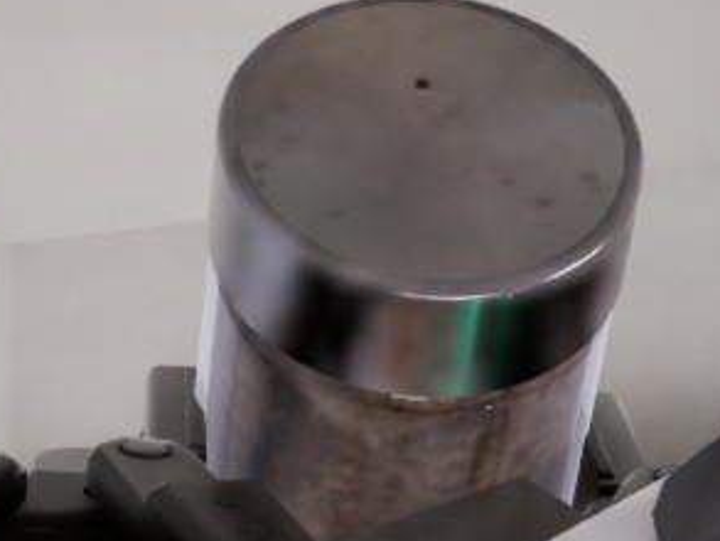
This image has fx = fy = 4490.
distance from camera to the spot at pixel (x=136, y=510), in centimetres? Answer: 45.3cm
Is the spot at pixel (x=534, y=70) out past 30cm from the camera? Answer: yes
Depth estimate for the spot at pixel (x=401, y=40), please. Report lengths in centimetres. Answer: 48.1cm
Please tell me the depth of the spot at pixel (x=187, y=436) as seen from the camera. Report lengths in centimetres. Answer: 48.4cm
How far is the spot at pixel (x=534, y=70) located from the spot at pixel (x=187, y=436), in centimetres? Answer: 5.4cm
